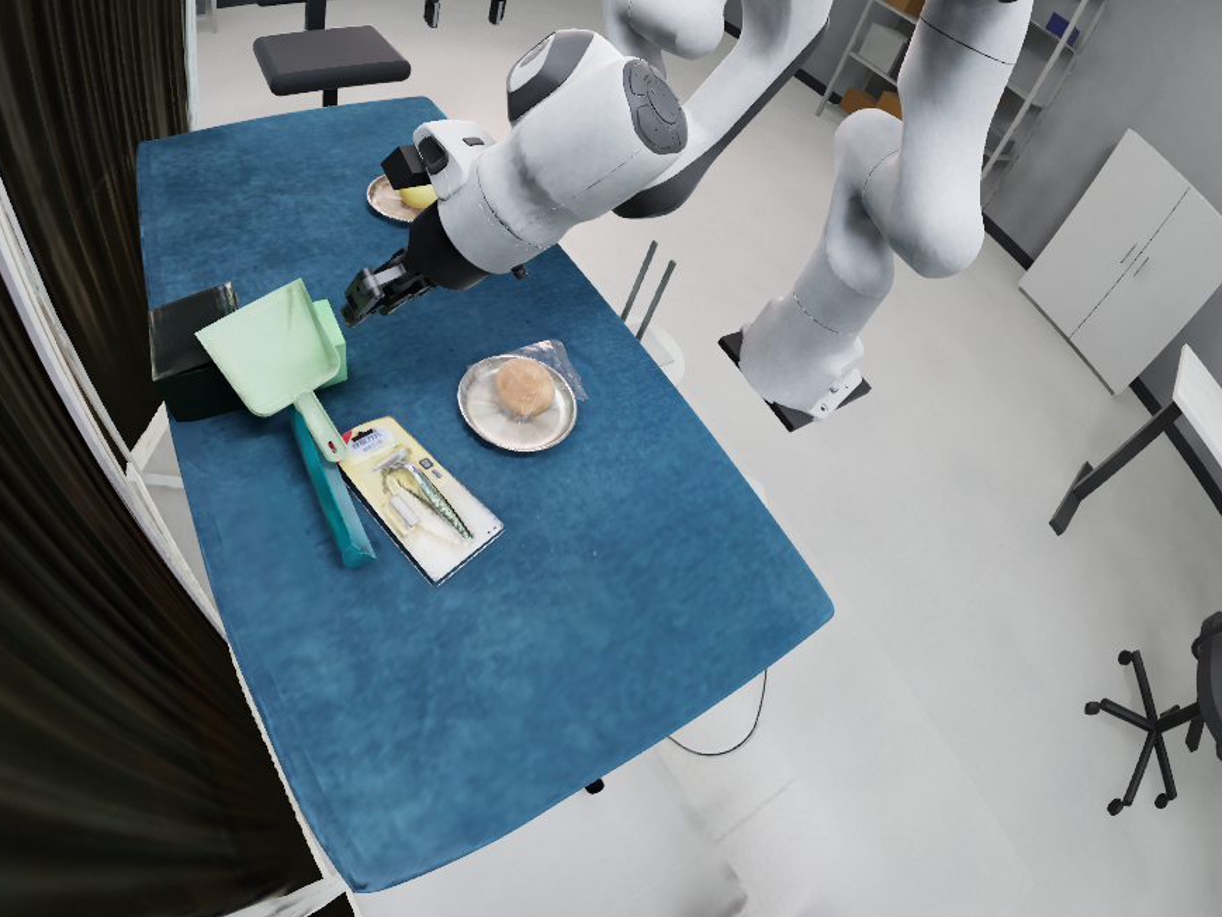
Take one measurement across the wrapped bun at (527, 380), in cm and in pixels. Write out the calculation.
Actual span ~ 8.4 cm
Edges: (513, 351), (544, 413)
Span in the image = sqrt((544 - 513)**2 + (413 - 351)**2) = 69 px
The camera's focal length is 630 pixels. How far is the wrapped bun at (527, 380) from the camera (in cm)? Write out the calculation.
Depth = focal length * actual span / span in the image = 630 * 8.4 / 69 = 76.7 cm
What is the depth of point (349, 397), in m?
0.69
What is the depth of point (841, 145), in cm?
66.8
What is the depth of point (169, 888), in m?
0.24
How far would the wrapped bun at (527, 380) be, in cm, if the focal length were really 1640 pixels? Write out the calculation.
Depth = focal length * actual span / span in the image = 1640 * 8.4 / 69 = 199.7 cm
